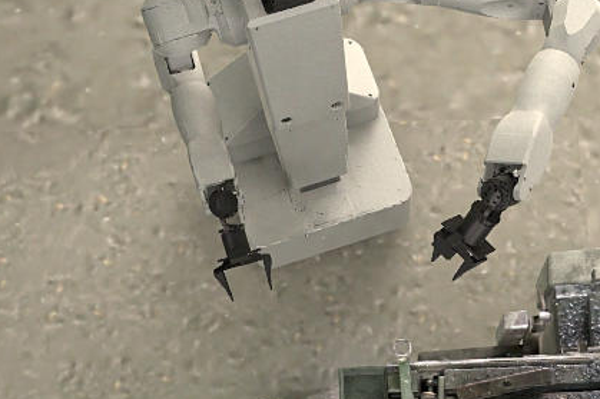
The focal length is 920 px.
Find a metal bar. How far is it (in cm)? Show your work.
Pixel: (523, 381)
Endpoints: (457, 395), (551, 374)
Size in the image = √((551 - 457)² + (395 - 374)²) = 96 px
Physical size ≈ 18.3 cm
Distance from the camera = focal length · physical size / size in the image = 920 · 18.3 / 96 = 175.4 cm
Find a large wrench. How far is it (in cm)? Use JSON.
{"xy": [407, 386], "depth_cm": 170.5}
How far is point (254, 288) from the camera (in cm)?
281.3
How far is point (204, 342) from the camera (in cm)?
276.0
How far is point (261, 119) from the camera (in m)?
2.531
